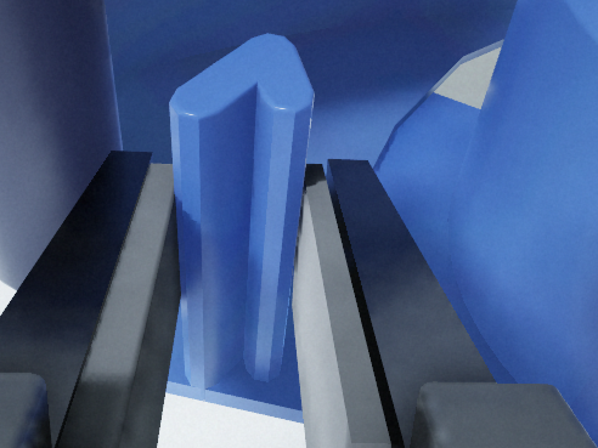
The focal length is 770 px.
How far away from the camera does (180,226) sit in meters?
0.070

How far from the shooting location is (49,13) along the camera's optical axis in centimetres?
6.8

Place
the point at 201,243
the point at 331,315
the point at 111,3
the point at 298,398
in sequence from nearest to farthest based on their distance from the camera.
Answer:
the point at 331,315 → the point at 201,243 → the point at 298,398 → the point at 111,3

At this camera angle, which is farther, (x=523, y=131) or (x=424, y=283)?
(x=523, y=131)

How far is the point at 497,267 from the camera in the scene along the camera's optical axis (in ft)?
0.302

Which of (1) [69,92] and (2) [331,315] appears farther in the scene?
(1) [69,92]

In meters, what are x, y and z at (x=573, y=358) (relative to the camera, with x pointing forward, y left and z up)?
(0.085, -0.030, -0.015)

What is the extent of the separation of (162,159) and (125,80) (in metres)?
0.019

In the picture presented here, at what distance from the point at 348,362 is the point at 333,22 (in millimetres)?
103

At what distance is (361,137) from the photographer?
119 mm

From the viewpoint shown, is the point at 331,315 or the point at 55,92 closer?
the point at 331,315

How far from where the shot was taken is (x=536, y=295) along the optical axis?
86 mm

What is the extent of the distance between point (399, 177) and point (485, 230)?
0.025 meters

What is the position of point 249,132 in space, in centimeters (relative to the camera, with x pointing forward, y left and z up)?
(6.6, 0.4, 0.8)

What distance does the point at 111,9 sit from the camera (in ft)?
0.379

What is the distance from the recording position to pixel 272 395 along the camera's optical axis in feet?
0.298

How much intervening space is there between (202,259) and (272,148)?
0.048ft

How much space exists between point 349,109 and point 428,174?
0.055 feet

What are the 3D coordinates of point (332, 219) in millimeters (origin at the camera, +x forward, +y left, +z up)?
(63, -3, 0)

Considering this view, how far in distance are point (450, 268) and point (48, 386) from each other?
73 millimetres

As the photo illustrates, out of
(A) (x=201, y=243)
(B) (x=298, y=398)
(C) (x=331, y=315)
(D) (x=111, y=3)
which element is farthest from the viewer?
(D) (x=111, y=3)

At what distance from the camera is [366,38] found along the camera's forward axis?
0.137 meters

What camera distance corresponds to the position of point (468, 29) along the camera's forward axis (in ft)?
0.463
